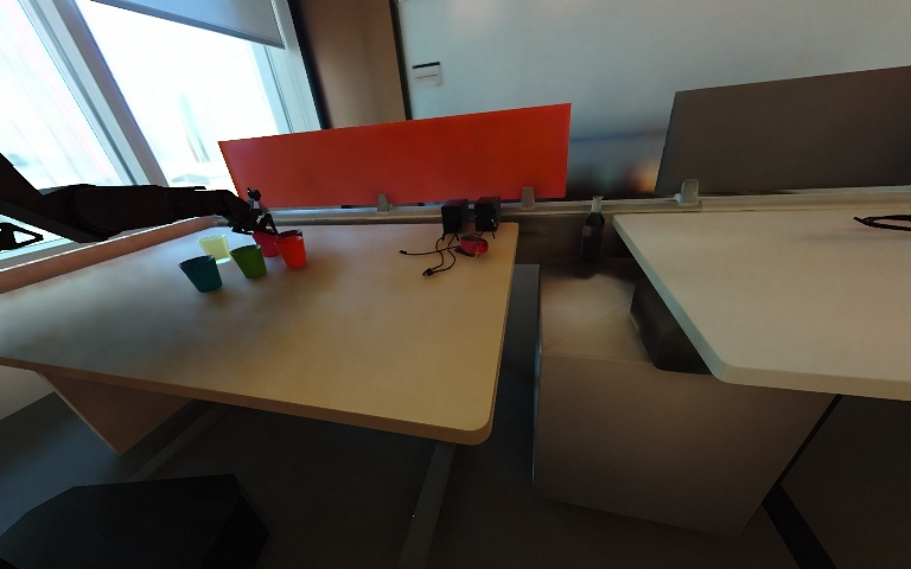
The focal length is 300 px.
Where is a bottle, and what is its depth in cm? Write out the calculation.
Position in the image: (588, 245)
Edges: (589, 261), (598, 195)
Apparent size = sqrt((598 - 589)^2 + (261 - 195)^2) = 67 px
True size: about 23.4 cm
Distance from the camera = focal length * true size / apparent size = 300 * 23.4 / 67 = 104.8 cm
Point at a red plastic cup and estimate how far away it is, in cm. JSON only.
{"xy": [293, 251], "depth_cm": 88.3}
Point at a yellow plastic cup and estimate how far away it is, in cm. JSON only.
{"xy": [211, 248], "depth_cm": 98.1}
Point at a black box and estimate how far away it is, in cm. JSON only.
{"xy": [484, 208], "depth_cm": 102.8}
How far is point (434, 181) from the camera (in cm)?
121.1
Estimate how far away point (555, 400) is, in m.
0.74
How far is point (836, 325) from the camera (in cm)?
45.0
